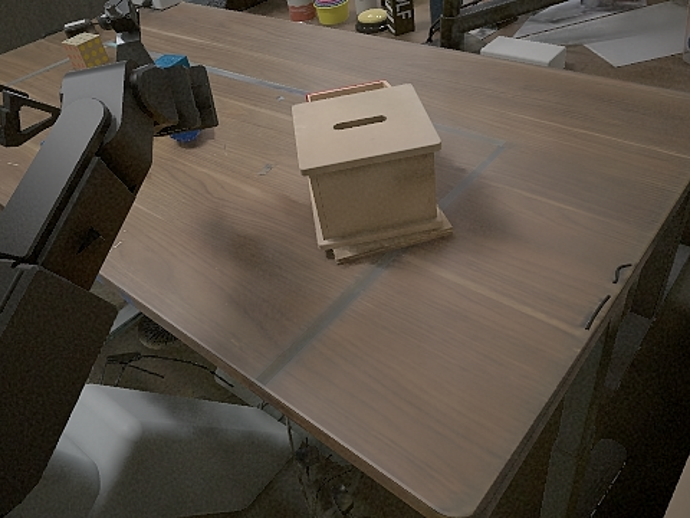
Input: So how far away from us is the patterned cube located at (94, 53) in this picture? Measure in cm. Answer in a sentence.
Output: The distance from the camera to the patterned cube located at (94, 53) is 120.5 centimeters.
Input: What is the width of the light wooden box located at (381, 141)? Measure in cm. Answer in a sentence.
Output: The width of the light wooden box located at (381, 141) is 13.4 centimeters.
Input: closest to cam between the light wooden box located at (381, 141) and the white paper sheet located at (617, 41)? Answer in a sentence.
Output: Of the light wooden box located at (381, 141) and the white paper sheet located at (617, 41), nearest the camera position is the light wooden box.
